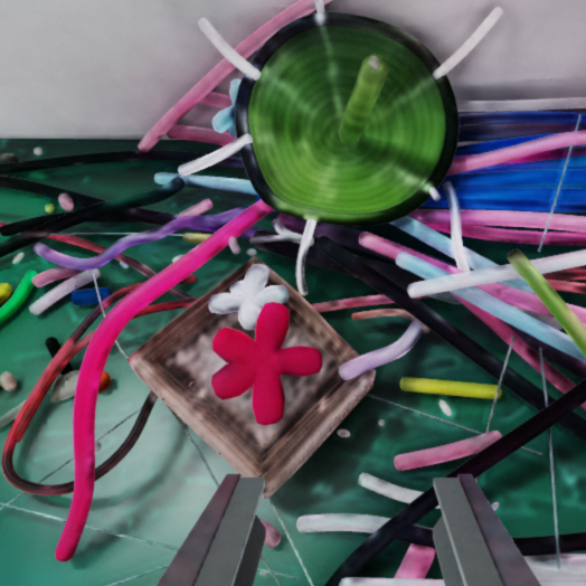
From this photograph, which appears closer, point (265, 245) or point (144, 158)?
point (265, 245)

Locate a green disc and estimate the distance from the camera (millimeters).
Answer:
(352, 143), 312 millimeters

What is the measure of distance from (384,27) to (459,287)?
141 millimetres

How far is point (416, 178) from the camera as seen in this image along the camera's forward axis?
294 millimetres

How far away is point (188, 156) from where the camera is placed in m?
0.387

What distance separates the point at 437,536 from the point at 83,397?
15.6cm

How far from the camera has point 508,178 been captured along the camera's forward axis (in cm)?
27.9

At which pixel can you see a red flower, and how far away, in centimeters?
(232, 380), 24.7 centimeters

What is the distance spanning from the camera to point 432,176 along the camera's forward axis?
0.283 meters

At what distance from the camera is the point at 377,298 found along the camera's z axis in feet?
0.978

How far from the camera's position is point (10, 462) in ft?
0.956

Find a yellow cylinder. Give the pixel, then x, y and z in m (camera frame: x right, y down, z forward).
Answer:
(456, 388), at (0.080, 0.046, 0.268)

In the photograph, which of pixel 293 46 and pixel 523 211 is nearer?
pixel 523 211

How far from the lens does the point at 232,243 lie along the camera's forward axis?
10.93 inches

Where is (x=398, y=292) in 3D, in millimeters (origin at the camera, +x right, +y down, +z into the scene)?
(54, -1, 281)

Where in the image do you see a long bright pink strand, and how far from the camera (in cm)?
(88, 381), 24.7 cm

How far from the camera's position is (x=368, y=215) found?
28.2cm

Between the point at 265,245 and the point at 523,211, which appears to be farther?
the point at 265,245

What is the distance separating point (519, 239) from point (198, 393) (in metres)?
0.175

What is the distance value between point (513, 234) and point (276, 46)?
0.155 m

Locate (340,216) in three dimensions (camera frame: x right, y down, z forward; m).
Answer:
(0.025, -0.039, 0.282)
